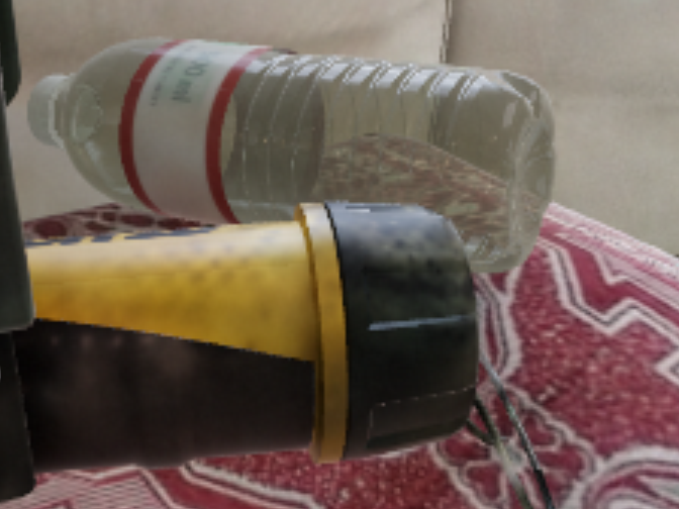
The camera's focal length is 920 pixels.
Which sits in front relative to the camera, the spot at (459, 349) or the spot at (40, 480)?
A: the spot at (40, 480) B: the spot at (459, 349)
B
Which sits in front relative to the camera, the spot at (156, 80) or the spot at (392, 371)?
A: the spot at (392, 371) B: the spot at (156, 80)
A
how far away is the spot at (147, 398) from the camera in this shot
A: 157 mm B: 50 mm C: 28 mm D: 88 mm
A
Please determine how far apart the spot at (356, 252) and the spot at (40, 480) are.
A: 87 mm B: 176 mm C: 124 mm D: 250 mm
C
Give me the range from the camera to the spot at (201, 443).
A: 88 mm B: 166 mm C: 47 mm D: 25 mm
B
